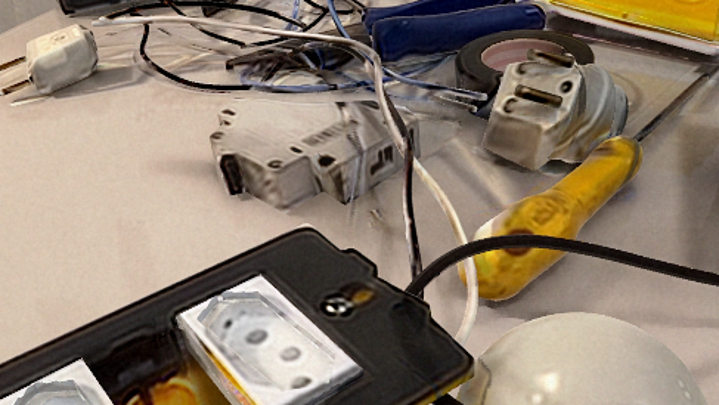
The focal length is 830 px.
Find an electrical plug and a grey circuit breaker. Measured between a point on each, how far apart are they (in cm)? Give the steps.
Electrical plug: pixel (580, 104), depth ≈ 31.7 cm
Grey circuit breaker: pixel (270, 166), depth ≈ 32.4 cm
Offset across the image ≈ 12.2 cm
Depth offset = 32.4 - 31.7 = 0.7 cm
Straight-line distance = sqrt(offset across the image^2 + depth offset^2) = sqrt(12.2^2 + 0.7^2) = 12.2 cm
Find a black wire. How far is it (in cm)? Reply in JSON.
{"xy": [452, 257], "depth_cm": 21.9}
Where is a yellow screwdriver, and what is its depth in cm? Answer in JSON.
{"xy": [555, 204], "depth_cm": 28.0}
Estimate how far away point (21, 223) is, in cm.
34.0
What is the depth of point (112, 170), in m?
0.37
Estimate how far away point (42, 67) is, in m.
0.43
